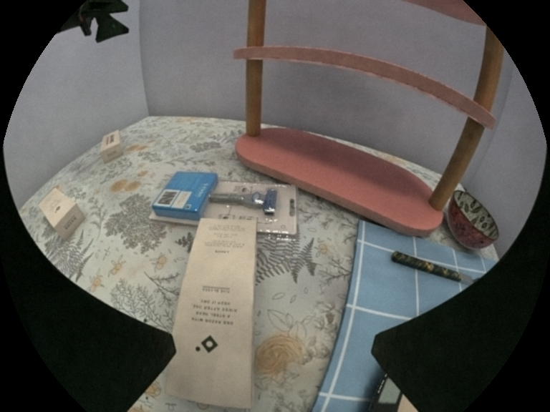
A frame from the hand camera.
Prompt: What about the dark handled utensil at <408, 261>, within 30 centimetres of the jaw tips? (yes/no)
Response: Yes

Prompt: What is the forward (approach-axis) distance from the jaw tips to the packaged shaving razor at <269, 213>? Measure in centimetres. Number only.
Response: 15.1

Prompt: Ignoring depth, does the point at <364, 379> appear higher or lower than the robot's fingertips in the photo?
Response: Lower

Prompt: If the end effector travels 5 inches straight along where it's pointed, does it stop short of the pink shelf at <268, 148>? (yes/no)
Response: Yes

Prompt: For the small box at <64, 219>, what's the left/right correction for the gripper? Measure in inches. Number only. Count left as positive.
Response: 12.3

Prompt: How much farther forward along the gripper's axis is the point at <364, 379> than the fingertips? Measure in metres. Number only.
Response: 0.036

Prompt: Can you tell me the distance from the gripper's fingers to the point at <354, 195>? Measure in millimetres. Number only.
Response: 216

